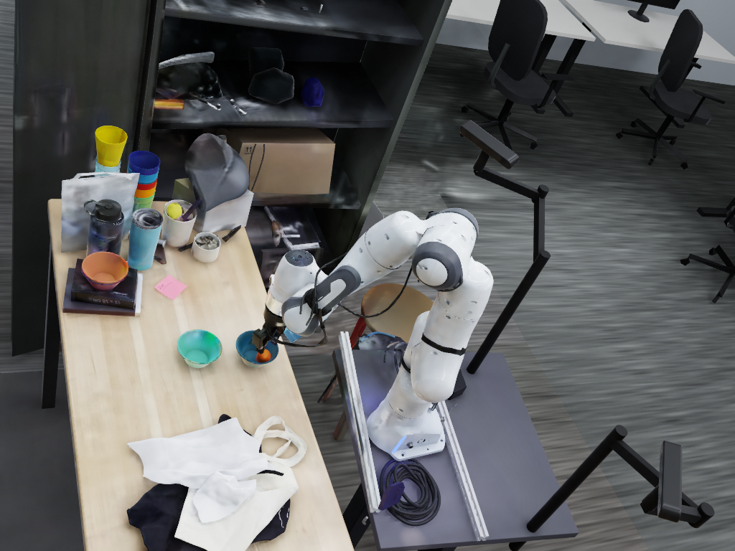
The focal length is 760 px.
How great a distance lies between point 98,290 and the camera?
6.860 ft

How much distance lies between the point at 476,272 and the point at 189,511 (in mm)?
831

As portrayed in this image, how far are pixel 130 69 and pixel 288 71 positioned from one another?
2.528 feet

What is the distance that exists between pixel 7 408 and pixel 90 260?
1185 millimetres

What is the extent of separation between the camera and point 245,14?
2478 mm

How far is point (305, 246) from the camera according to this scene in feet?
10.636

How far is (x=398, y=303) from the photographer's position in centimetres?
301.2

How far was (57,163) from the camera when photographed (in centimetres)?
252.5

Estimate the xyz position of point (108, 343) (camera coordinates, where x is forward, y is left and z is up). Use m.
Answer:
(2.038, 0.690, -0.181)

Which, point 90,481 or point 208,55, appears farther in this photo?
point 208,55

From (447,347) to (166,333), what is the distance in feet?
2.721

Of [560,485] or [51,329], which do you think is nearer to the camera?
[51,329]

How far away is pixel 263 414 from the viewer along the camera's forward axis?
2033 mm

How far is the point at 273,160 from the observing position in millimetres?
2984

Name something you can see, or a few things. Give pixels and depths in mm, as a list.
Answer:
- white cloth (221, 444): 1832 mm
- orange bowl (103, 273): 2132 mm
- dark water bottle (108, 229): 2103 mm
- blue tumbler (144, 239): 2167 mm

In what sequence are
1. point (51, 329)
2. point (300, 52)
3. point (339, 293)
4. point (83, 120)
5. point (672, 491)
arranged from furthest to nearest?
point (300, 52), point (51, 329), point (83, 120), point (339, 293), point (672, 491)

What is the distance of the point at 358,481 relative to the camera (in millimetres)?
3186

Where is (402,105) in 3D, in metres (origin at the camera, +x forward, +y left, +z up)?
(2.901, -0.132, 0.644)
